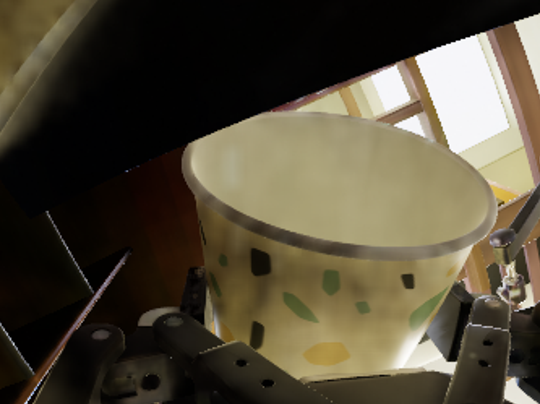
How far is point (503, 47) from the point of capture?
0.934 m

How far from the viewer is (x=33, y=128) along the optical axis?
110 mm

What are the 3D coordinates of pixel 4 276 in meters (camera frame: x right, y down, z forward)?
(-0.215, 0.060, 0.328)

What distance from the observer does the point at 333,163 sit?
0.172m

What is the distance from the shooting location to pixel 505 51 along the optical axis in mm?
936

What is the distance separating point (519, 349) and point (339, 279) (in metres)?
0.067

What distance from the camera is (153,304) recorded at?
47.2 centimetres

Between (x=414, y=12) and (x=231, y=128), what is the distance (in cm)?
11.1

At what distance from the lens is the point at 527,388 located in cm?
11.7

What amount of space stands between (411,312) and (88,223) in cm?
40.6

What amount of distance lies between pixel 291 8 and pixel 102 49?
1.56 inches

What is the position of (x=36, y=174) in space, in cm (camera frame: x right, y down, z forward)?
(-7.0, -0.9, 12.7)

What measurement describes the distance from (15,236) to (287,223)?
0.248m

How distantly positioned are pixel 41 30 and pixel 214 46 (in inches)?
1.44

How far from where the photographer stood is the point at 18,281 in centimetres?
32.9

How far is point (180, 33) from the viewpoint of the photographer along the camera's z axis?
0.211 feet

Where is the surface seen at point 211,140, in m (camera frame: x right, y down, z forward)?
(-0.018, -0.019, 0.144)

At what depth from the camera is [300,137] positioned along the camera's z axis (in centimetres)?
16.8
